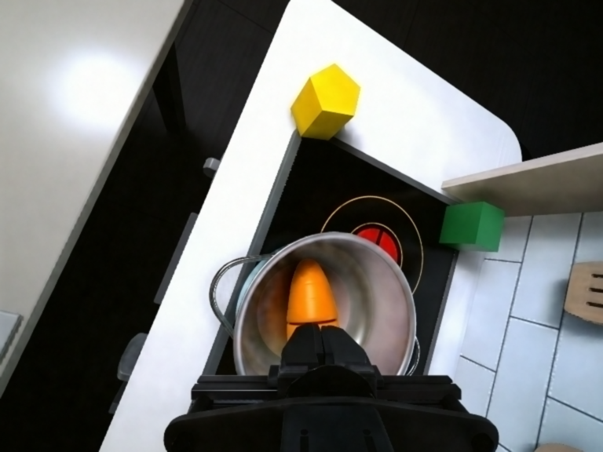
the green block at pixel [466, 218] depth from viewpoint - 0.250 m
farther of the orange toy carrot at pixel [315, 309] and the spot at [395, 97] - the spot at [395, 97]
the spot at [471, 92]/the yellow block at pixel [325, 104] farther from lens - the spot at [471, 92]
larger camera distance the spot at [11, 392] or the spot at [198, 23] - the spot at [198, 23]
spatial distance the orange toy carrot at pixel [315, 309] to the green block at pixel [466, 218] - 0.162 m
